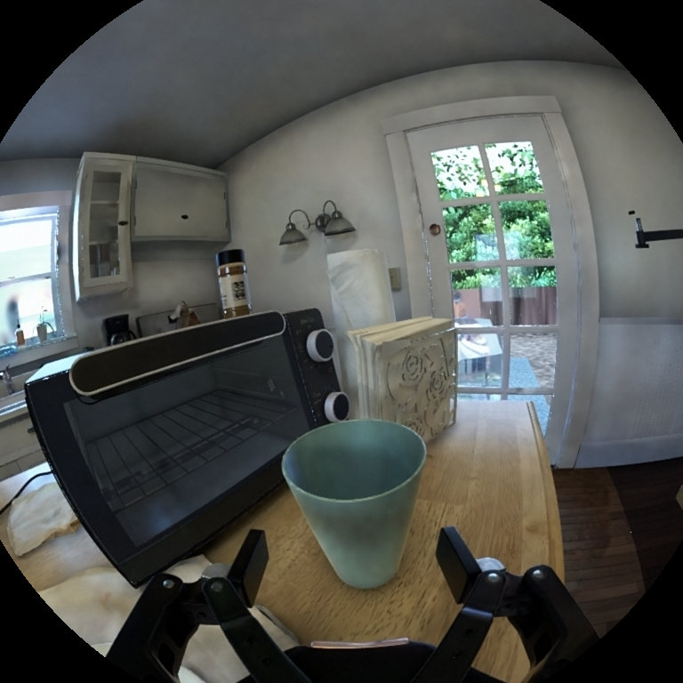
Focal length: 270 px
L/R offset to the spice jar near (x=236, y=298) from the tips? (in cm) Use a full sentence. The lateral move that lines the hand up with the spice jar near (x=236, y=298) is 15.6 centimetres to the left.
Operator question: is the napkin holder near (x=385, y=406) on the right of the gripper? Yes
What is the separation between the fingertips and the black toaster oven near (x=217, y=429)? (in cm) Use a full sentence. The black toaster oven near (x=217, y=429) lies roughly 16.3 centimetres from the fingertips.
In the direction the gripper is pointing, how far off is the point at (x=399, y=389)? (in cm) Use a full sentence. Counting only the direction the gripper points, the point at (x=399, y=389) is ahead of the jaw tips by 19.4 centimetres.
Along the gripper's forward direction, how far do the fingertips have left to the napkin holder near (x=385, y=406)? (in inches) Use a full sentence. Only counting the approach direction, the napkin holder near (x=385, y=406) is forward of the fingertip plane by 7.1 inches.
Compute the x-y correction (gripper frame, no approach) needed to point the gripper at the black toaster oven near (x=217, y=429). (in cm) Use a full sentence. The sideways and vertical offset from the gripper's axis to the black toaster oven near (x=217, y=429) is 12.1 centimetres to the left and 1.9 centimetres up.
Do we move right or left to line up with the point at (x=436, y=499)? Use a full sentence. The side of the gripper that the point at (x=436, y=499) is on is the right.
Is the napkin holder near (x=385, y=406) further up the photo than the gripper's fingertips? Yes.
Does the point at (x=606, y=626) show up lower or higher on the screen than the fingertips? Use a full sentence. In the image, the point at (x=606, y=626) appears lower than the fingertips.
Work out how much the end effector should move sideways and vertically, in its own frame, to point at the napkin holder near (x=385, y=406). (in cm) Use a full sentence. In the end effector's frame, pointing the fingers straight at the napkin holder near (x=385, y=406) calls for a shift of 4.4 centimetres to the right and 2.7 centimetres up.
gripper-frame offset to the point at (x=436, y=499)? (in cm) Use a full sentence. Measured from the fingertips in the gripper frame, the point at (x=436, y=499) lies 9.7 centimetres to the right, 7.0 centimetres down and 13.0 centimetres forward.
